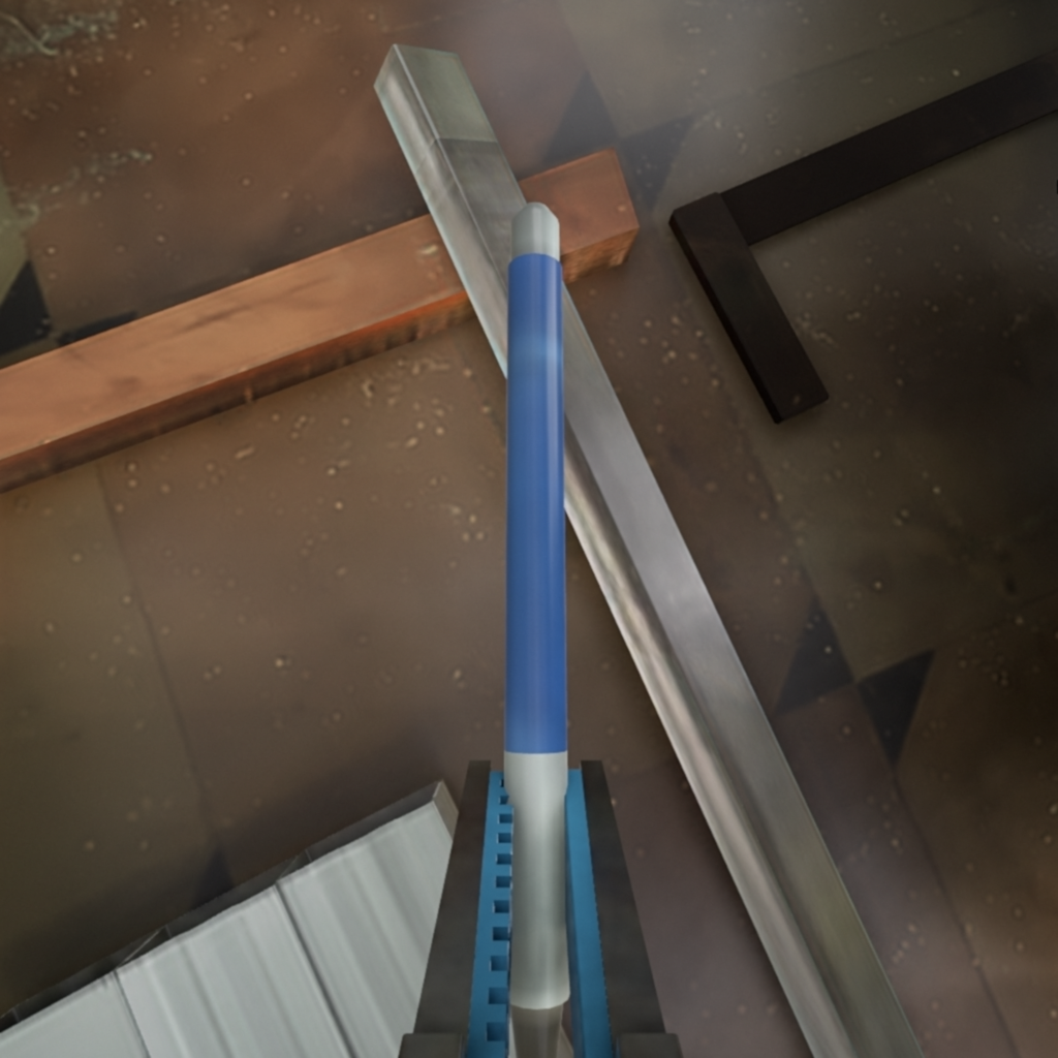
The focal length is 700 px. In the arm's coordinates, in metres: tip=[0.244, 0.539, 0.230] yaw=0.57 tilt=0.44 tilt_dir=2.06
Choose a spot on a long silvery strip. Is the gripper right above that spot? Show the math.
Long silvery strip: at (723, 730)
Spot straight below the gripper: (515, 685)
Error right in the picture ≈ 0.086 m
Error up in the picture ≈ -0.015 m
Picture right, in the arm's axes = (cos(yaw), sin(yaw)) = (cos(0.57), sin(0.57)) = (0.842, 0.540)
Picture up, in the arm's axes = (-sin(yaw), cos(yaw)) = (-0.540, 0.842)
Move = error right × picture right + error up × picture up = 0.086 × (0.842, 0.540) + (-0.015) × (-0.540, 0.842) = (0.081, 0.034) m
New position = tip + move = (0.244, 0.539) + (0.081, 0.034) = (0.325, 0.573) m
Distance to move = √(0.081² + 0.034²) = 0.088 m
Lined up (within 0.02 m)? 0.088 ≥ 0.02, so no
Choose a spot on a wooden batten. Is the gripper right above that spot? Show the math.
Wooden batten: at (240, 359)
Spot straight below the gripper: (515, 685)
Error right in the picture ≈ -0.124 m
Error up in the picture ≈ 0.149 m
Picture right, in the arm's axes = (cos(yaw), sin(yaw)) = (cos(0.57), sin(0.57)) = (0.842, 0.540)
Picture up, in the arm's axes = (-sin(yaw), cos(yaw)) = (-0.540, 0.842)
Move = error right × picture right + error up × picture up = -0.124 × (0.842, 0.540) + 0.149 × (-0.540, 0.842) = (-0.185, 0.058) m
New position = tip + move = (0.244, 0.539) + (-0.185, 0.058) = (0.059, 0.597) m
Distance to move = √((-0.185)² + 0.058²) = 0.194 m
Lined up (within 0.02 m)? 0.194 ≥ 0.02, so no
